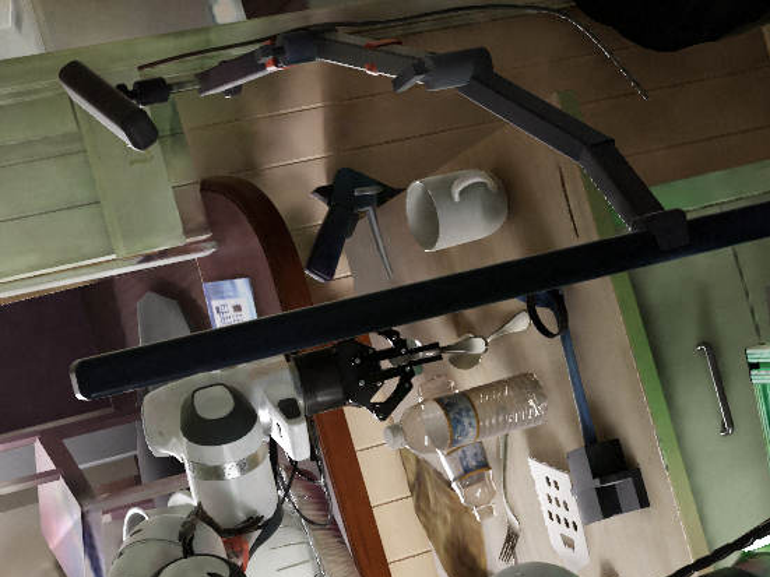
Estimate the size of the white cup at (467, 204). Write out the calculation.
Real size ≈ 12.0 cm
Edge pixels: (406, 220), (505, 195)
Apparent size = √((505 − 406)² + (220 − 195)²) = 102 px
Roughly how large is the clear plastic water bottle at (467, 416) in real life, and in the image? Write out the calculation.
Real size ≈ 17.7 cm
Edge pixels: (404, 434), (544, 395)
Apparent size = √((544 − 404)² + (434 − 395)²) = 145 px
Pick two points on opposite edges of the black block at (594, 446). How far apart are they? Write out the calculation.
Real size ≈ 21.1 cm
Edge pixels: (562, 335), (615, 516)
Apparent size = √((615 − 562)² + (516 − 335)²) = 189 px
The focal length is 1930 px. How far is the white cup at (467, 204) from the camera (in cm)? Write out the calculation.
Distance from the camera = focal length × real size / apparent size = 1930 × 12.0 / 102 = 227.1 cm
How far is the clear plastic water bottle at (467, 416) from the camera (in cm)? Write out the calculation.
Distance from the camera = focal length × real size / apparent size = 1930 × 17.7 / 145 = 235.6 cm
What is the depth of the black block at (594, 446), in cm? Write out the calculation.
Distance from the camera = focal length × real size / apparent size = 1930 × 21.1 / 189 = 215.5 cm
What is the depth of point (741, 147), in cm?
303.0
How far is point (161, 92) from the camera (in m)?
1.89
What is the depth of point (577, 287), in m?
2.14
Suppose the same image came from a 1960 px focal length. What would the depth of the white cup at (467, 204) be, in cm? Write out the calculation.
Distance from the camera = focal length × real size / apparent size = 1960 × 12.0 / 102 = 230.6 cm
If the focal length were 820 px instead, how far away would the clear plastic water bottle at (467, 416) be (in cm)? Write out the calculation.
Distance from the camera = focal length × real size / apparent size = 820 × 17.7 / 145 = 100.1 cm
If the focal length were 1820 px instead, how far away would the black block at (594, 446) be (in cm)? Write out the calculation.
Distance from the camera = focal length × real size / apparent size = 1820 × 21.1 / 189 = 203.2 cm
